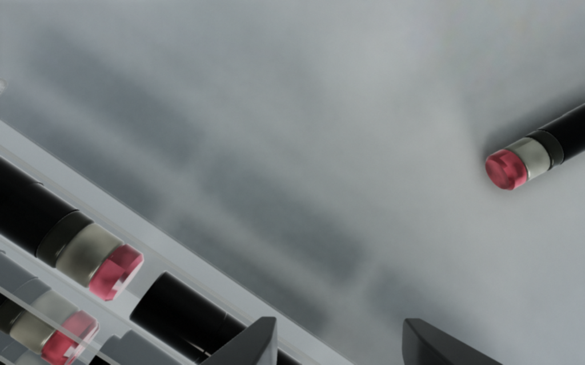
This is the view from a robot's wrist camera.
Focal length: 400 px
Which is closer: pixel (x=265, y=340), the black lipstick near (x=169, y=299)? Pixel (x=265, y=340) is nearer.
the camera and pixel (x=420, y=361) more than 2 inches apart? yes
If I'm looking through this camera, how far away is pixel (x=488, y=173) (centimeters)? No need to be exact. Somewhere near 18 centimeters.
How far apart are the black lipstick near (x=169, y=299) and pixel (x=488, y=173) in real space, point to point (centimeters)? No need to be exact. Roughly 15 centimeters.
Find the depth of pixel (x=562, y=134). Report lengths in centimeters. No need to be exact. Pixel (x=562, y=134) sits about 17 centimeters away.
